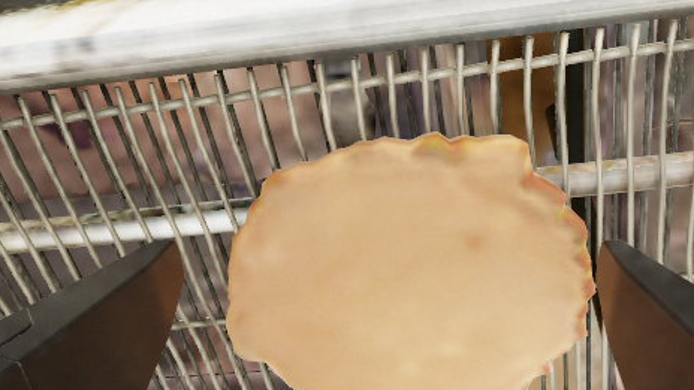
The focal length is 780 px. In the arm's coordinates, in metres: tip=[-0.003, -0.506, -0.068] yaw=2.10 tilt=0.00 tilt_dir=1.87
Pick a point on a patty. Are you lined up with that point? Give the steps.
Patty: pixel (350, 251)
Where the gripper would land: (392, 195)
Gap right in the picture ~ -0.011 m
Gap up in the picture ~ -0.017 m
Picture right, in the arm's axes = (cos(yaw), sin(yaw)) = (cos(2.10), sin(2.10)) = (-0.505, 0.863)
Picture up, in the arm's axes = (-sin(yaw), cos(yaw)) = (-0.863, -0.505)
Move = gap right * picture right + gap up * picture up = -0.011 * (-0.505, 0.863) + (-0.017) * (-0.863, -0.505) = (0.020, -0.001) m
New position = tip + move = (-0.003, -0.506) + (0.020, -0.001) = (0.017, -0.507) m
Distance to move = sqrt(0.020**2 + (-0.001)**2) = 0.02002 m
Lined up (within 0.02 m)? 0.02002 >= 0.02, so no
